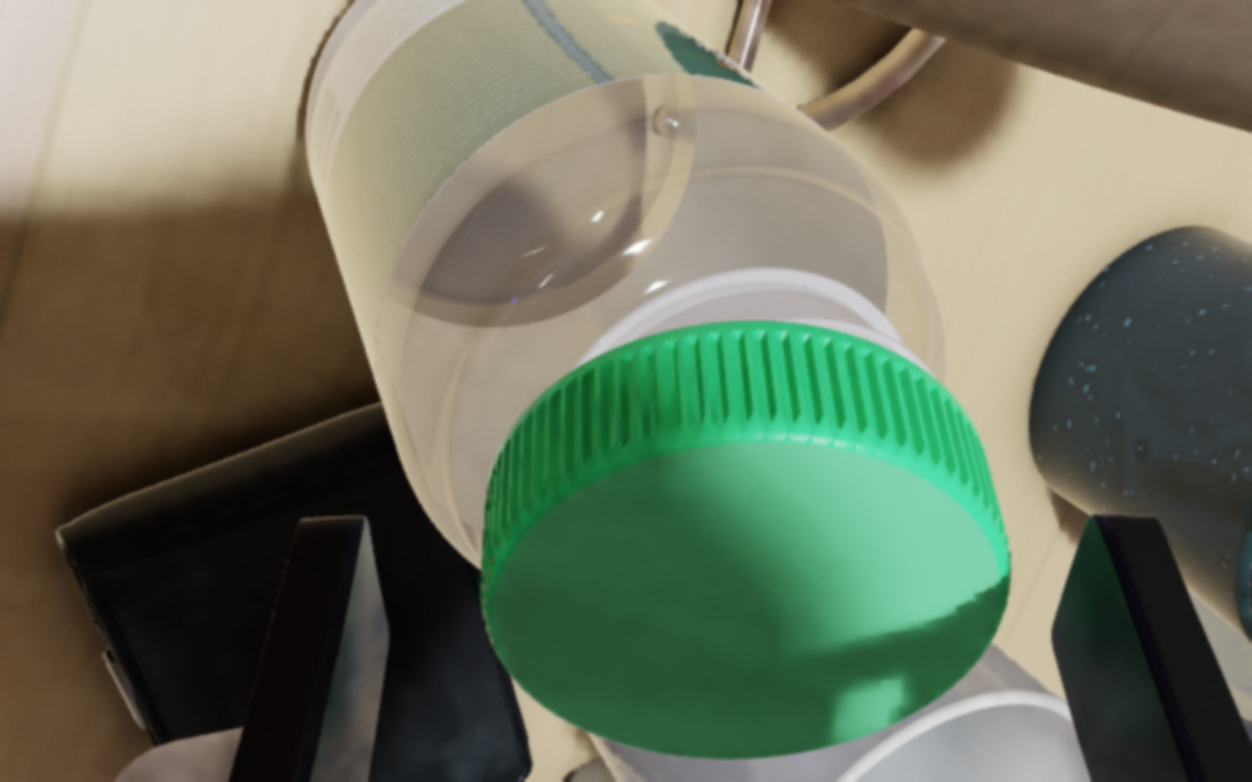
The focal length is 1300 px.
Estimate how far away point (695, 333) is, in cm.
13.7
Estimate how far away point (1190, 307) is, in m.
0.362
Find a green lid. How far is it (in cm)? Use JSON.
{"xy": [776, 588], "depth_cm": 14.2}
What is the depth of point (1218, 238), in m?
0.387
